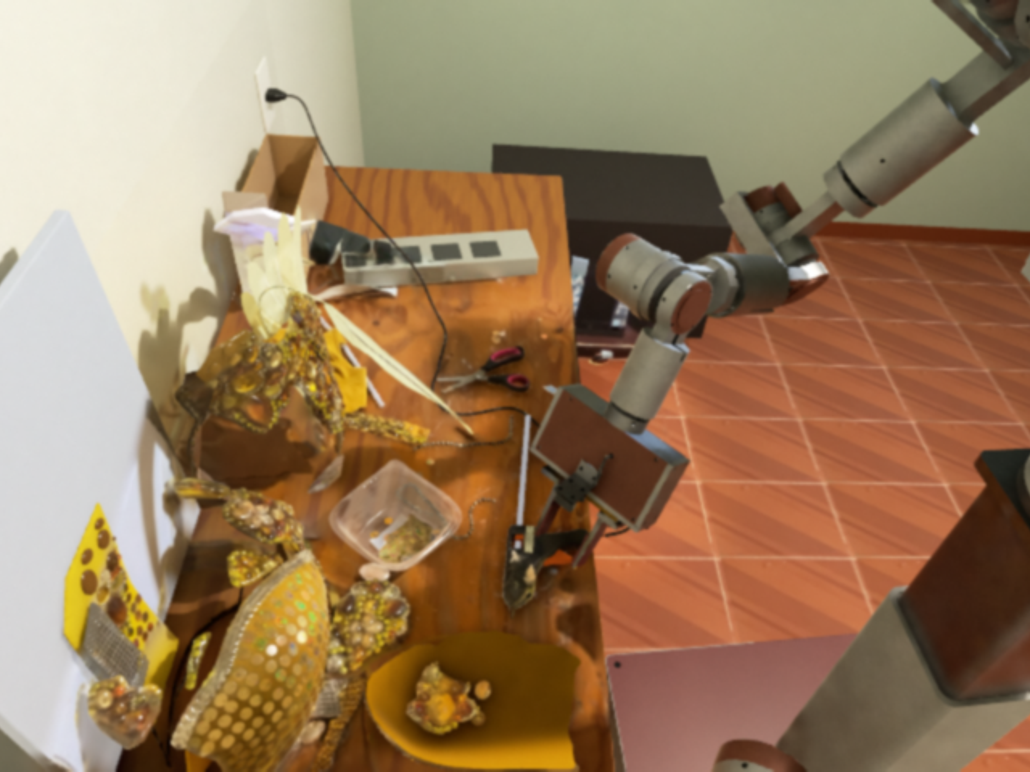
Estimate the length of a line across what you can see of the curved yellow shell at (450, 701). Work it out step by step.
Real span ≈ 21.5 cm
Edges: (364, 701), (570, 701)
Apparent span = 570 − 364 = 206 px
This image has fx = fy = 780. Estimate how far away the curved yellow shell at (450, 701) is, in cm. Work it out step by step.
Distance from the camera = focal length × real span ÷ apparent span = 780 × 21.5 ÷ 206 = 81.4 cm
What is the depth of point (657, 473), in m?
0.77
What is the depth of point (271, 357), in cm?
82.2
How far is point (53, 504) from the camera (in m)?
0.64
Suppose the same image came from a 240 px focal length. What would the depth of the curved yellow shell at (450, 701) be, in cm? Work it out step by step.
Distance from the camera = focal length × real span ÷ apparent span = 240 × 21.5 ÷ 206 = 25.0 cm
